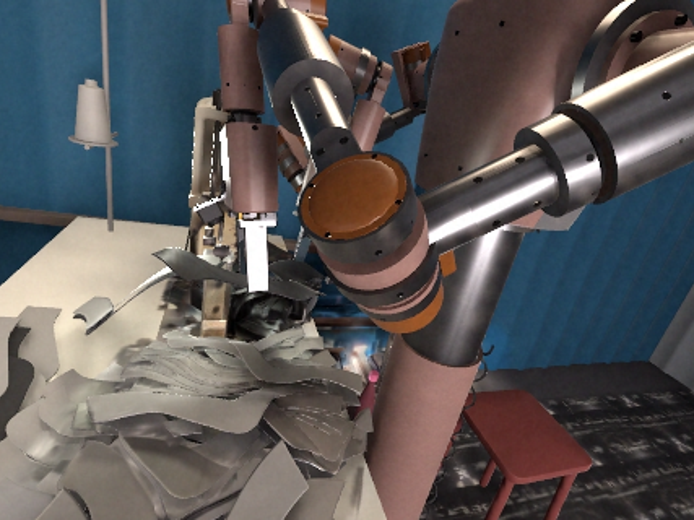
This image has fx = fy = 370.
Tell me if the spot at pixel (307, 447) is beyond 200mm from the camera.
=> yes
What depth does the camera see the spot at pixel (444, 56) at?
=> 591mm
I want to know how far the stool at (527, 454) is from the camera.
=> 977mm
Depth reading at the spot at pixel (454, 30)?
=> 568mm
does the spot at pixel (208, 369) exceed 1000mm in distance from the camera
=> no
